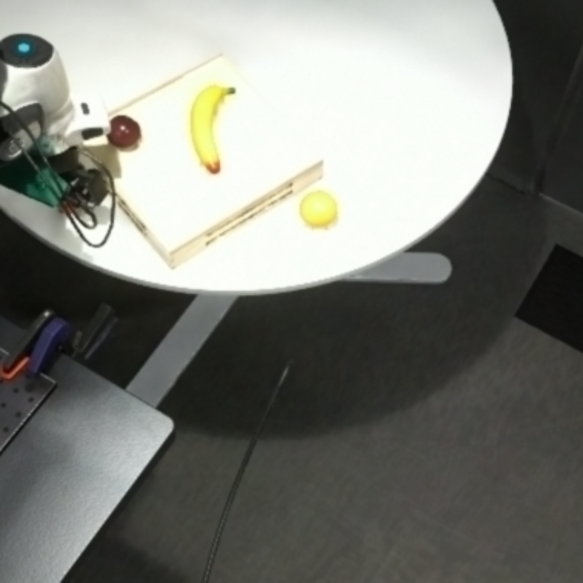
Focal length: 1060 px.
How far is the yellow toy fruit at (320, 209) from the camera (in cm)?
165.8
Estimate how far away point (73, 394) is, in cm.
146.8
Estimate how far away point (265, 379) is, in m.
2.393
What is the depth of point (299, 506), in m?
2.250
